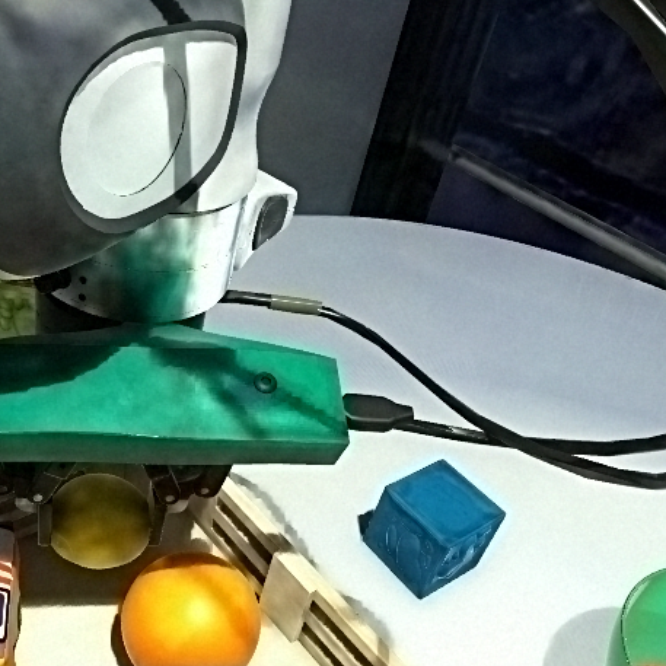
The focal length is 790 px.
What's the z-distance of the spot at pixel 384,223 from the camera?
The depth is 90.6cm.
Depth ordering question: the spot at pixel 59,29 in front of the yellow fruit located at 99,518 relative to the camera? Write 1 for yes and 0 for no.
1
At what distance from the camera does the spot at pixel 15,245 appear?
About 18.8cm from the camera.
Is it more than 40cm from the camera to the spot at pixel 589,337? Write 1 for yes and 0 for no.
1
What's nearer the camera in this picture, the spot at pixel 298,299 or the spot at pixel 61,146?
The spot at pixel 61,146 is closest.
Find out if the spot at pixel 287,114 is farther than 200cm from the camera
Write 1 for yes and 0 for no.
0
